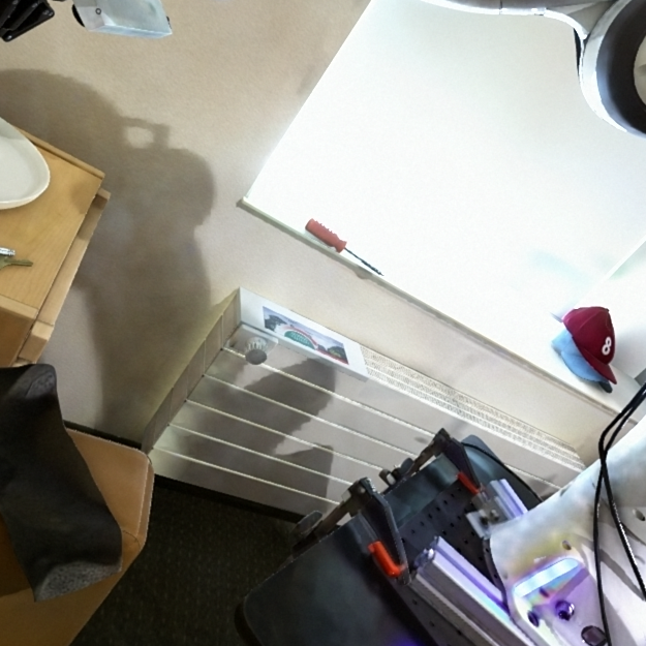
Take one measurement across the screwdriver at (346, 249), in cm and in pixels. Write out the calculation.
Actual size: about 18.6 cm
Edges: (308, 222), (383, 275)
Size in the image = sqrt((383 - 308)^2 + (275 - 222)^2) = 92 px
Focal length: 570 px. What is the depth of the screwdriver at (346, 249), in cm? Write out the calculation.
Depth = focal length * actual size / size in the image = 570 * 18.6 / 92 = 115.2 cm
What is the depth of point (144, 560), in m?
1.252
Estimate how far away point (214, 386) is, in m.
1.127
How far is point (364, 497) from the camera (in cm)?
61.6
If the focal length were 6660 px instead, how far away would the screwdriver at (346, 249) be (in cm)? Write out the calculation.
Depth = focal length * actual size / size in the image = 6660 * 18.6 / 92 = 1346.5 cm
